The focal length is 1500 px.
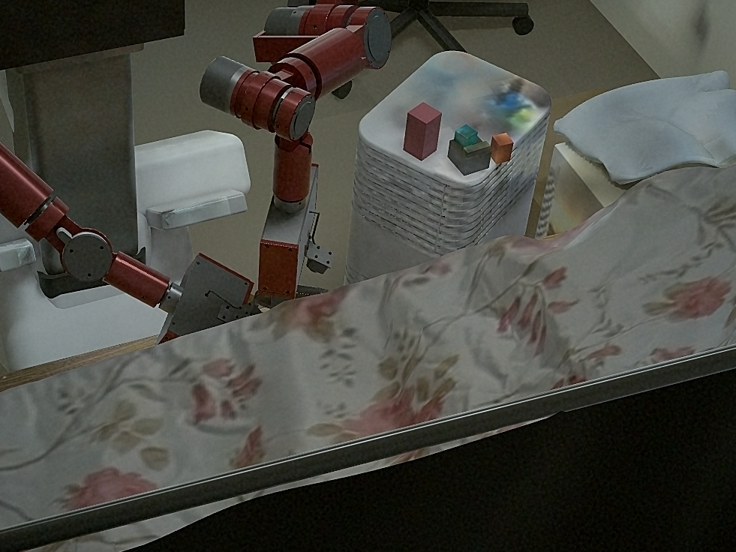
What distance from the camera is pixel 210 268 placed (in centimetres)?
192.4

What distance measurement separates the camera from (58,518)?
0.87 meters

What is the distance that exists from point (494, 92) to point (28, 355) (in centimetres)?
112.2

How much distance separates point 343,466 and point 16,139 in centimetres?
136.0

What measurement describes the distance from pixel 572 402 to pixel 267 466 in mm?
206

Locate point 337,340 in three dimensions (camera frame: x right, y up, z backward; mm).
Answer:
(-20, -43, -984)

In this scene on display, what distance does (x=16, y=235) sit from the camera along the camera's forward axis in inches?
86.29

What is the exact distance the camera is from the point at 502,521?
3.395ft

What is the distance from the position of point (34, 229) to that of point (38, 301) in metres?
0.47

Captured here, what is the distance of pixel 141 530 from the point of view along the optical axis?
104.2 cm

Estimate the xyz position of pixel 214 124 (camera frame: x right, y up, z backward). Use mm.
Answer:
(-381, 378, -3721)

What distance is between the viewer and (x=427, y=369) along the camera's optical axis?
108.2 centimetres

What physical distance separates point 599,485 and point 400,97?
6.158 ft

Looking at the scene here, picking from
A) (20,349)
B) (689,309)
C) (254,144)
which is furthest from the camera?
(254,144)

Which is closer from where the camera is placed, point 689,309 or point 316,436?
point 316,436

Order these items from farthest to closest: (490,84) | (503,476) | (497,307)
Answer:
(490,84)
(497,307)
(503,476)

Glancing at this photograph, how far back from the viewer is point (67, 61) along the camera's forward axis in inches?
76.70

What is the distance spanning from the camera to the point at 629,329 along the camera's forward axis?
1198 mm

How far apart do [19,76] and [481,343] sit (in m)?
1.10

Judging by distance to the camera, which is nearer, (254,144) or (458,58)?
(458,58)

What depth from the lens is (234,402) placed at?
980 mm

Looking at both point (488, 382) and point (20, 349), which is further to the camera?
point (20, 349)

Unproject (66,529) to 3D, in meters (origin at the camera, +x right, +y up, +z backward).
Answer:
(-0.175, -0.147, -0.868)
